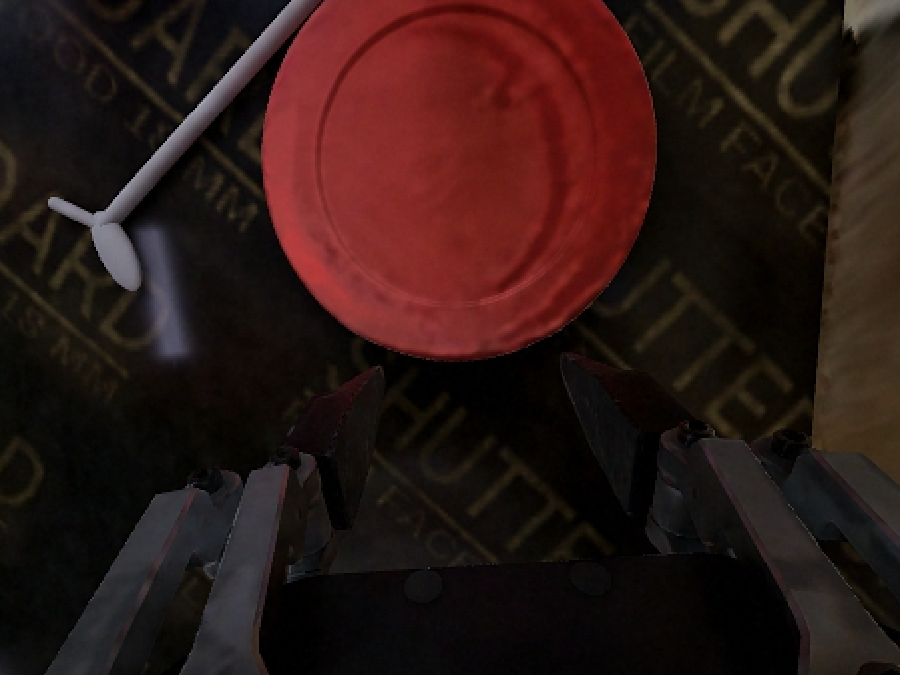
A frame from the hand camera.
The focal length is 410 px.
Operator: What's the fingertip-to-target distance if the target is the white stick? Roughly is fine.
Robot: 14 centimeters
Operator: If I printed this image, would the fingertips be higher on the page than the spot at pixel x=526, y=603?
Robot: Yes
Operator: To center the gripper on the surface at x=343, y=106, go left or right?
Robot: Left
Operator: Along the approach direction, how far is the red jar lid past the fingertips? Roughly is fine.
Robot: 2 centimeters
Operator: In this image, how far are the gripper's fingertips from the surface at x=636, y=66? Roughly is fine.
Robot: 10 centimeters
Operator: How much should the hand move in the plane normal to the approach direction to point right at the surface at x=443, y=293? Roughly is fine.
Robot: Left by 1 centimeter and up by 2 centimeters
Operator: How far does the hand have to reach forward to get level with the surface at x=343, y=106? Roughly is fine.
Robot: 3 centimeters
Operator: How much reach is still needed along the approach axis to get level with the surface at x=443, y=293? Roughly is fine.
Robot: 1 centimeter
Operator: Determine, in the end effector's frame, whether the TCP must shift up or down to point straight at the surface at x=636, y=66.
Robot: Up
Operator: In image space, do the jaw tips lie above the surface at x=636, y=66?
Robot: No
